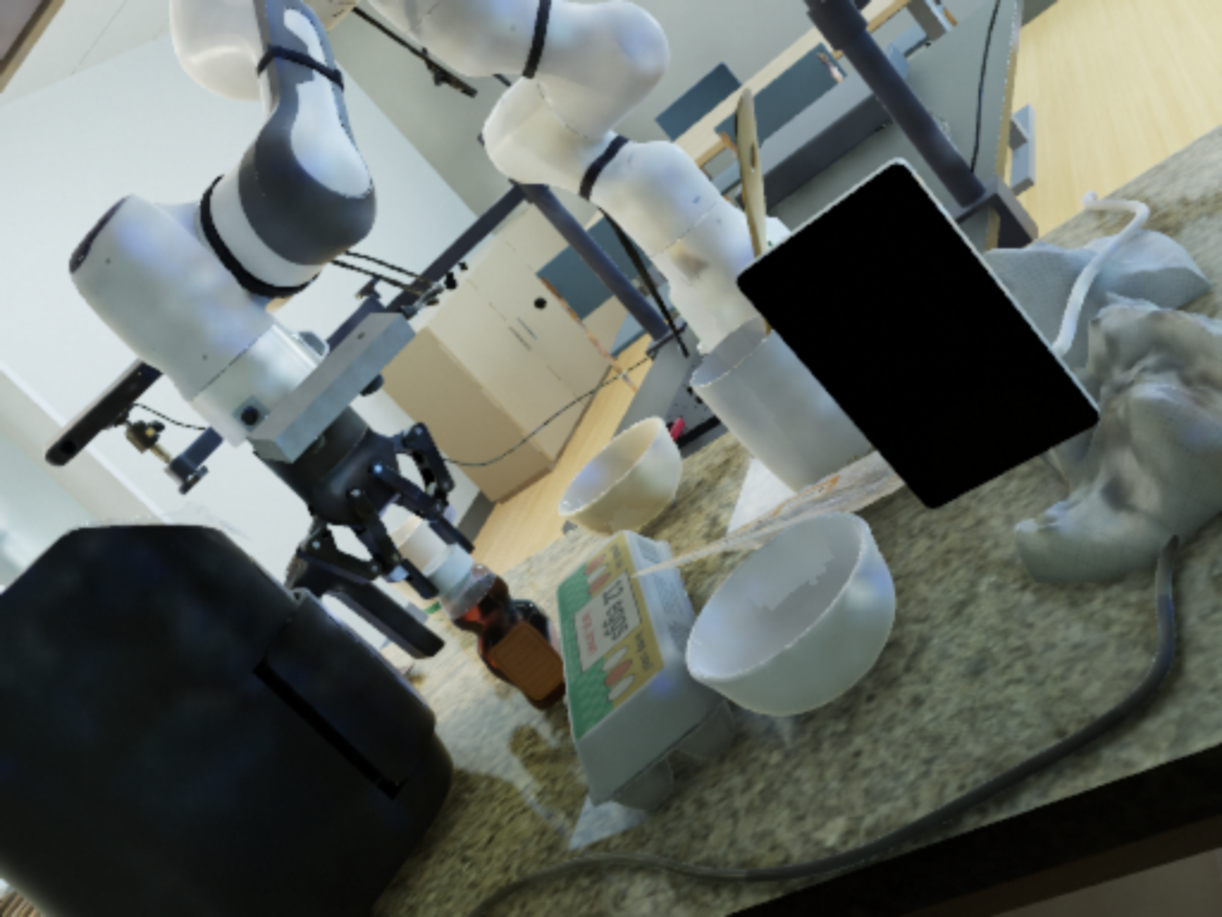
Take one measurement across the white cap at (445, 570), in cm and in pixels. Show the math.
Physical span ≈ 3.5 cm
Edge pixels: (432, 584), (465, 551)
Span in the image = sqrt((465 - 432)^2 + (584 - 551)^2) = 47 px
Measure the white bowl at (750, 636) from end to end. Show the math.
Physical span ≈ 11.6 cm
Edge pixels: (726, 697), (876, 547)
Span in the image = sqrt((876 - 726)^2 + (697 - 547)^2) = 212 px
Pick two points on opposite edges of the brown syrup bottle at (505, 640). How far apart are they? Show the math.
Physical span ≈ 6.1 cm
Edge pixels: (484, 662), (540, 606)
Span in the image = sqrt((540 - 484)^2 + (662 - 606)^2) = 79 px
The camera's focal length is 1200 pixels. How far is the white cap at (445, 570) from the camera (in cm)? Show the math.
Depth = focal length * physical span / span in the image = 1200 * 3.5 / 47 = 89.4 cm
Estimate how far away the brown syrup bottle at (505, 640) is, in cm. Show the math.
Depth = focal length * physical span / span in the image = 1200 * 6.1 / 79 = 92.7 cm
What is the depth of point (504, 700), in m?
1.04
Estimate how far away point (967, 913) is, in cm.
55.4
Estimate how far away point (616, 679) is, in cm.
73.7
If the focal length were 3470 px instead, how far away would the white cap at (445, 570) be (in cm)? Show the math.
Depth = focal length * physical span / span in the image = 3470 * 3.5 / 47 = 258.4 cm
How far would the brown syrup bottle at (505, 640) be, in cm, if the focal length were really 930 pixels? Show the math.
Depth = focal length * physical span / span in the image = 930 * 6.1 / 79 = 71.8 cm
